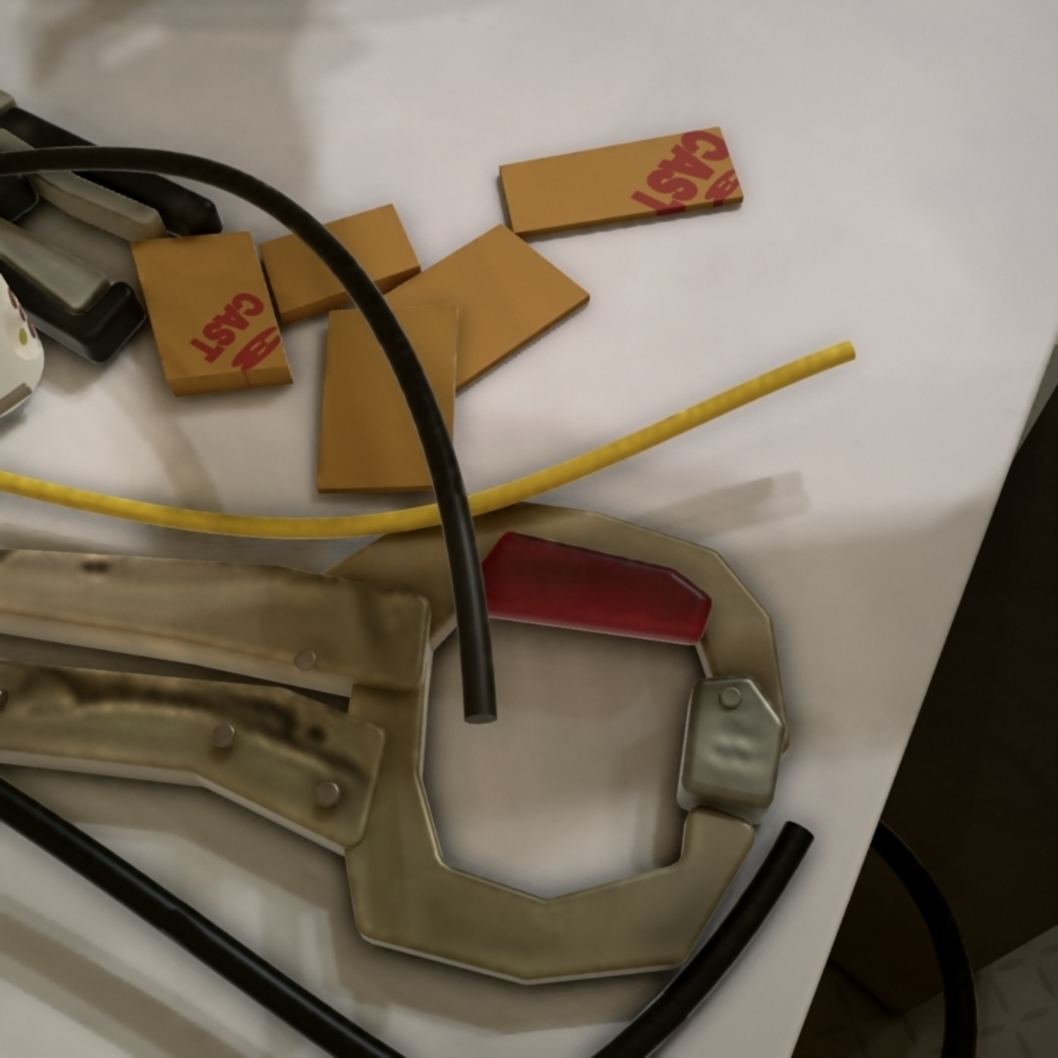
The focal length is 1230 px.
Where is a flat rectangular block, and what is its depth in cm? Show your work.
Location: (602, 189)
Edge pixels: (506, 204), (733, 164)
Apparent size = √((733 - 506)² + (204 - 164)²) = 230 px
Physical size ≈ 7.7 cm
Depth = focal length × physical size / apparent size = 1230 × 7.7 / 230 = 41.2 cm
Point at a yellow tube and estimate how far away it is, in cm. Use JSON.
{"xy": [232, 523], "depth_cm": 33.5}
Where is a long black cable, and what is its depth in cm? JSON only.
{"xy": [300, 1010], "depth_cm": 26.8}
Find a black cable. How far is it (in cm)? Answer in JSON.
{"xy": [731, 936], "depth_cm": 28.6}
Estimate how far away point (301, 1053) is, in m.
0.285
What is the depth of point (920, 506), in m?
0.349
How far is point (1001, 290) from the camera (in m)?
0.385
